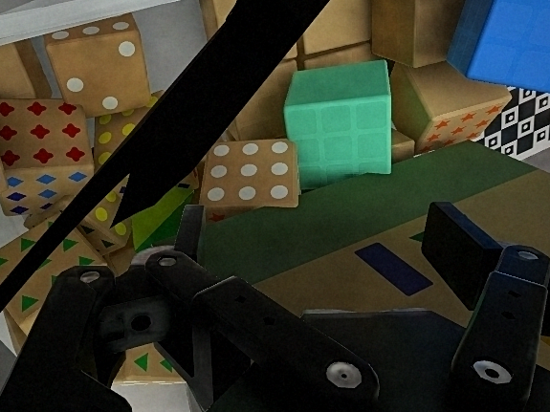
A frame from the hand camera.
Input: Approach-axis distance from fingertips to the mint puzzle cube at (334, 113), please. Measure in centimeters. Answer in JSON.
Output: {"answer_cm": 8.8}
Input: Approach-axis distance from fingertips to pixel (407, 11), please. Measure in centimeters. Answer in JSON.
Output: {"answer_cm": 13.4}
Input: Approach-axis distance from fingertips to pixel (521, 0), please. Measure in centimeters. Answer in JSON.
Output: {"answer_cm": 6.2}
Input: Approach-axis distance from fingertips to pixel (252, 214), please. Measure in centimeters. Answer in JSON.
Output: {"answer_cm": 5.1}
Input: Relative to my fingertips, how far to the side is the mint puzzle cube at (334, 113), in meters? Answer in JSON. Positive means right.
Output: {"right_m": 0.027}
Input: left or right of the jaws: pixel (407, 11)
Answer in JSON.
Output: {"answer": "right"}
